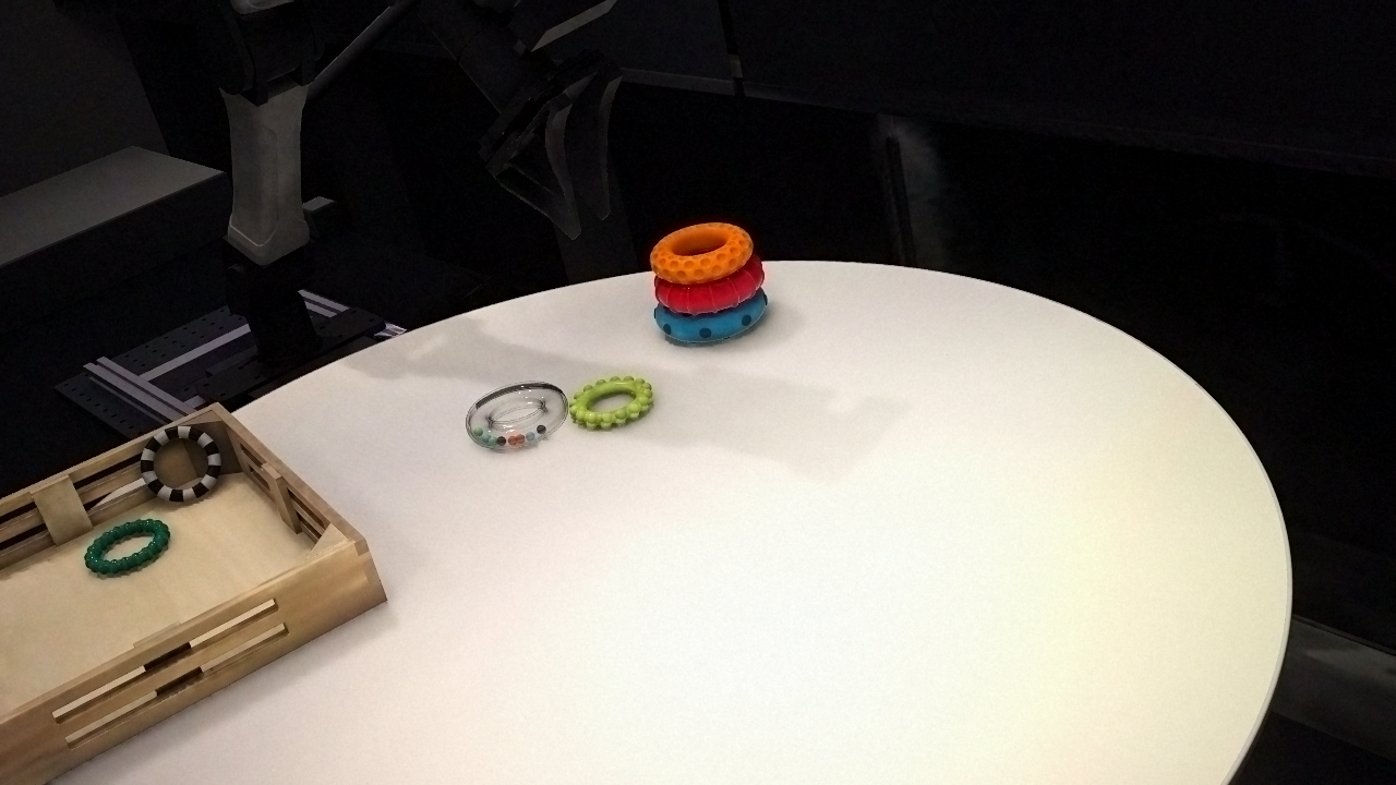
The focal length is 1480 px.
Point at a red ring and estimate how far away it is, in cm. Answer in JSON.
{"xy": [739, 288], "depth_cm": 123.3}
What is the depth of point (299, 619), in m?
0.98
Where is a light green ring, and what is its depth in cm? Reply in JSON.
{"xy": [601, 387], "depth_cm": 120.3}
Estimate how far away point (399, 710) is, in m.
0.91
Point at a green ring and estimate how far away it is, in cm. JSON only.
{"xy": [161, 533], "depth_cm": 112.4}
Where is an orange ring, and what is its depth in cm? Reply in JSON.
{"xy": [718, 266], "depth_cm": 122.2}
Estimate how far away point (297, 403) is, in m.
1.31
